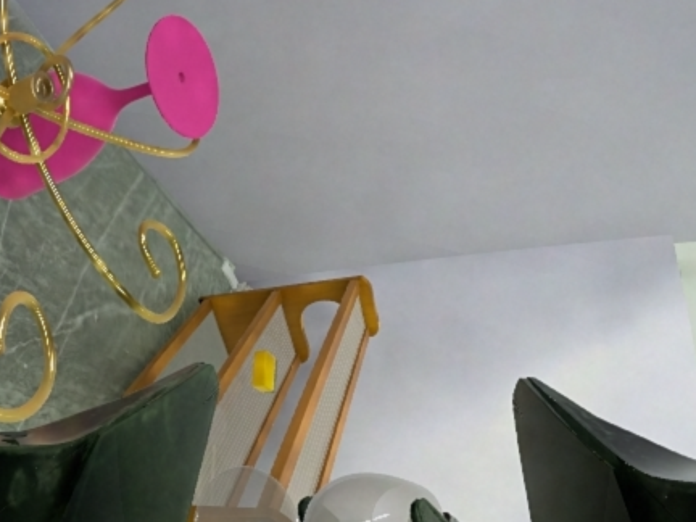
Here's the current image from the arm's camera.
(1) What distance is the wine glass rack at x=20, y=95 from the camera at in centimeters?
Solution: 17.7
(2) What distance is the spot at pixel x=140, y=471 from the camera at in centimeters?
Solution: 10.2
(3) What distance is the pink wine glass at x=166, y=57 from the camera at in centimeters?
Solution: 26.5
